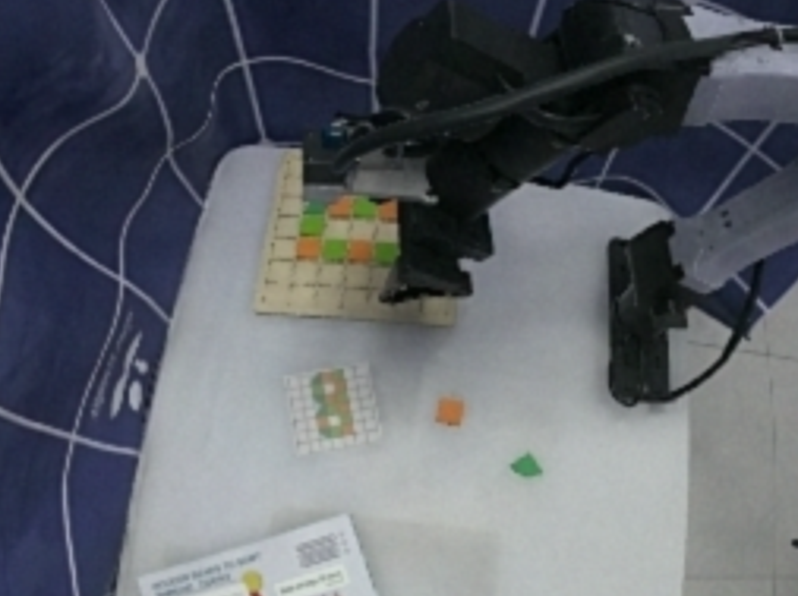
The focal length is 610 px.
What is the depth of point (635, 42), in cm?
26.7
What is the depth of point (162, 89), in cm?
45.3
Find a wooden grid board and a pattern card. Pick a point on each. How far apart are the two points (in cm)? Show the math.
Wooden grid board: pixel (310, 294), depth ~ 65.6 cm
Pattern card: pixel (335, 402), depth ~ 62.7 cm
Difference across the image ~ 12.1 cm
Depth difference = 65.6 - 62.7 = 2.9 cm
Distance = sqrt(difference across the image**2 + depth difference**2) = sqrt(12.1**2 + 2.9**2) = 12.4 cm
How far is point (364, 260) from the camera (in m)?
0.665
